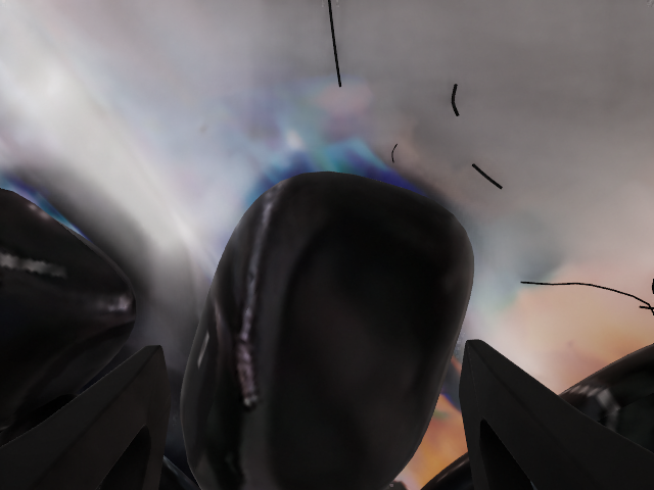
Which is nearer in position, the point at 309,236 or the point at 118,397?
the point at 118,397

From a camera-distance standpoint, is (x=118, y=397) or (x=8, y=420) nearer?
(x=118, y=397)

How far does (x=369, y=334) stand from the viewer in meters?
0.17

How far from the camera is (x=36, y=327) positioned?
0.594 feet

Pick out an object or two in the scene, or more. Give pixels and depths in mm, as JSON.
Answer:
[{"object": "black case", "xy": [360, 361], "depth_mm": 179}]

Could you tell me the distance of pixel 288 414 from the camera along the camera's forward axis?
7.27 inches

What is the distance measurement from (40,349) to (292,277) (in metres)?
0.08

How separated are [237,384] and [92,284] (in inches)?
2.21

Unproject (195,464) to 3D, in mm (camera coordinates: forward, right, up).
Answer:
(202, -44, -74)

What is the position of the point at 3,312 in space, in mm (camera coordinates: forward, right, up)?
(178, -96, -20)

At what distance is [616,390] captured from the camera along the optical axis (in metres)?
0.19

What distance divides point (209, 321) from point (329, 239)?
0.06 metres

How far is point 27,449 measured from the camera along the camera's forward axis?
72mm

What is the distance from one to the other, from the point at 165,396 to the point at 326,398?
0.08 m

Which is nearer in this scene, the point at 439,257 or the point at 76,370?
the point at 439,257

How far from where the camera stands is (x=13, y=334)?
181mm

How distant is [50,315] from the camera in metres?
0.18

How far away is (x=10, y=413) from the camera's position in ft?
0.65
